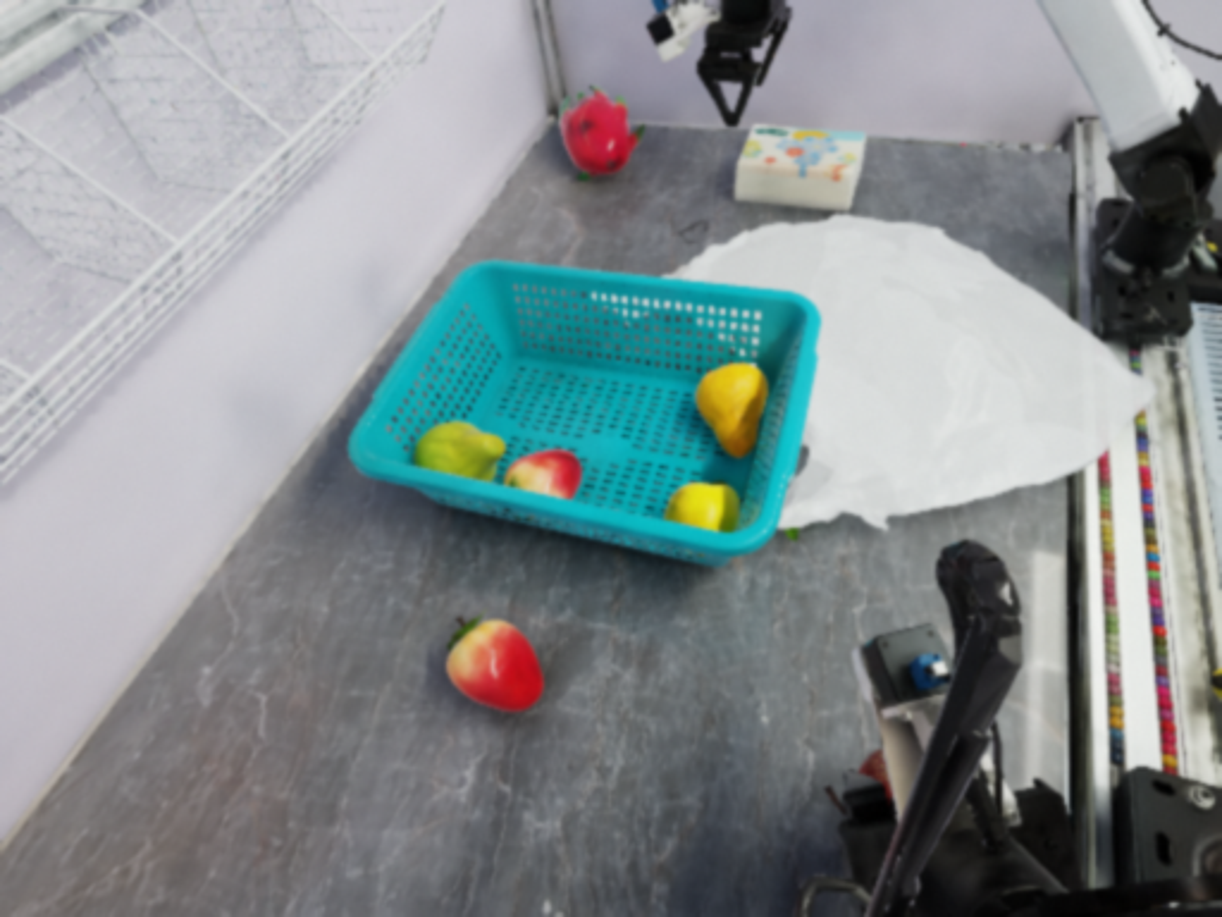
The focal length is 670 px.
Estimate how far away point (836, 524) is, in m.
0.568
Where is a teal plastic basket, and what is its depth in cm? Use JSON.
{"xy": [488, 304], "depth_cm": 68.9}
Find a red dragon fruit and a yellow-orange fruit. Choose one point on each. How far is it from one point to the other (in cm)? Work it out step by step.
Red dragon fruit: at (607, 130), depth ≈ 86.6 cm
Yellow-orange fruit: at (738, 399), depth ≈ 59.3 cm
Difference in the image plane ≈ 39.2 cm
Depth difference = 86.6 - 59.3 = 27.3 cm
Total distance = sqrt(difference in the image plane^2 + depth difference^2) = sqrt(39.2^2 + 27.3^2) = 47.8 cm
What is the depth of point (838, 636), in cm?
51.2
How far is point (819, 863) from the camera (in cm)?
42.9
